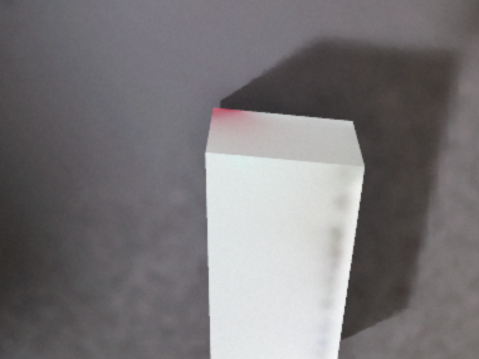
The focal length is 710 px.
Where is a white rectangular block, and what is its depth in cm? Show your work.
Location: (283, 223)
Endpoints: (208, 258), (350, 265)
Size in the image = √((350 - 208)² + (265 - 258)²) = 142 px
Actual size ≈ 2.9 cm
Depth = focal length · actual size / size in the image = 710 · 2.9 / 142 = 14.5 cm
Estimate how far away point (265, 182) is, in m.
0.136
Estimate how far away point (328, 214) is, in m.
0.141
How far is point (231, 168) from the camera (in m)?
0.134
